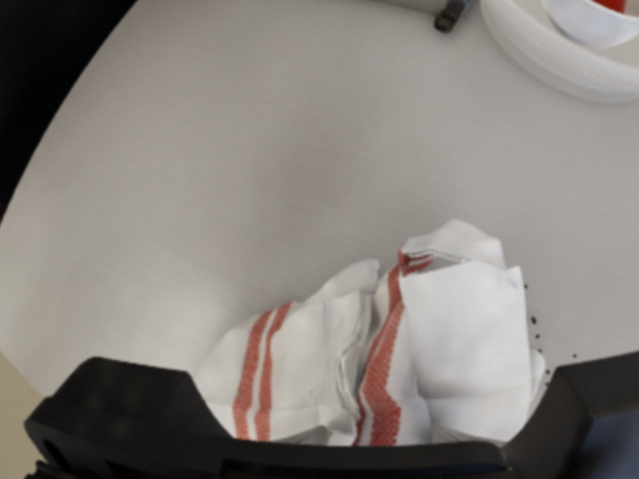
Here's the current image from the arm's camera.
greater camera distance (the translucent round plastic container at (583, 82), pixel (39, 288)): Pixel (39, 288).
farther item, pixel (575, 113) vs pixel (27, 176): Pixel (27, 176).
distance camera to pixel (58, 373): 0.316 m.
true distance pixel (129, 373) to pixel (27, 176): 0.475 m.
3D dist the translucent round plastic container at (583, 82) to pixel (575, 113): 0.040 m.
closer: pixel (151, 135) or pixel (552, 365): Pixel (552, 365).
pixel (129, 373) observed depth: 0.050 m.
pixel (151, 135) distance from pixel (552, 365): 0.413 m.
